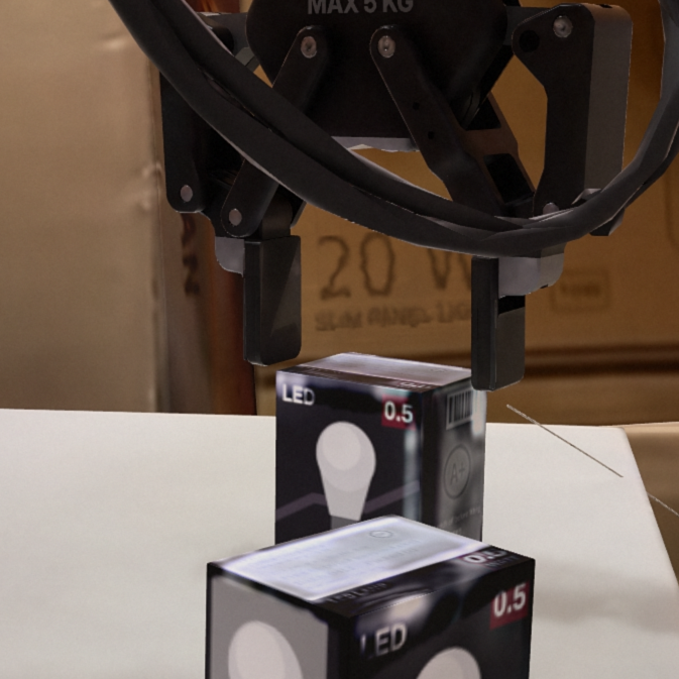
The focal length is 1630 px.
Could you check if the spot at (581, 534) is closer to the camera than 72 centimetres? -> Yep.
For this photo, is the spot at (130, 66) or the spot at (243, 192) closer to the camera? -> The spot at (243, 192).
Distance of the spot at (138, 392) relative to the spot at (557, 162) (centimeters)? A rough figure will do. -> 48 centimetres.
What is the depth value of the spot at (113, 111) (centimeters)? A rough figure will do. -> 86 centimetres.
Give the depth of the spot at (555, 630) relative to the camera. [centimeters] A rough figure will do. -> 44 centimetres.
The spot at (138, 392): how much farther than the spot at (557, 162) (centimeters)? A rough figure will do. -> 45 centimetres.
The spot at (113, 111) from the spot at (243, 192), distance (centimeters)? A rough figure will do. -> 40 centimetres.
